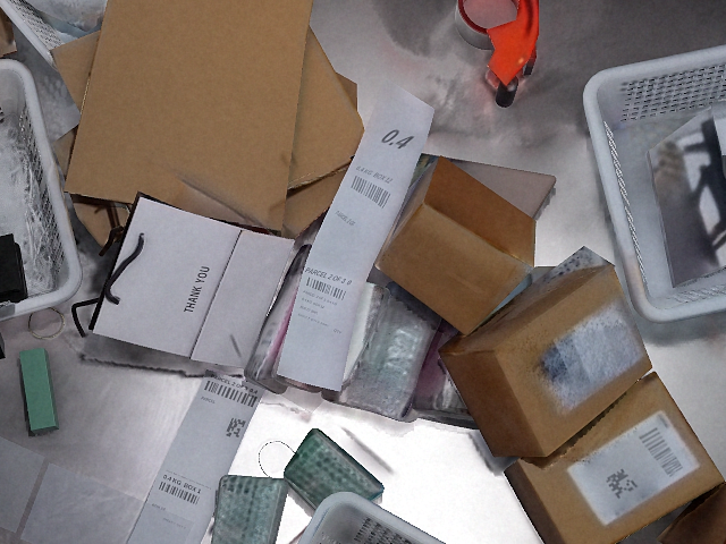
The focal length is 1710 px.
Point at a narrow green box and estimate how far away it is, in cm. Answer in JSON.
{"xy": [39, 356], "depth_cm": 204.5}
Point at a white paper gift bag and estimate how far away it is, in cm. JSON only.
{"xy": [204, 289], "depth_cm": 197.4}
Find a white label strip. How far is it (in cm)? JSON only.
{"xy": [342, 258], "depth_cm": 195.1}
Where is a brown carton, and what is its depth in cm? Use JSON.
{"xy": [462, 244], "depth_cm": 189.9}
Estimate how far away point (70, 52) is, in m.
2.032
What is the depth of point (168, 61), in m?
2.014
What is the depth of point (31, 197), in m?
2.066
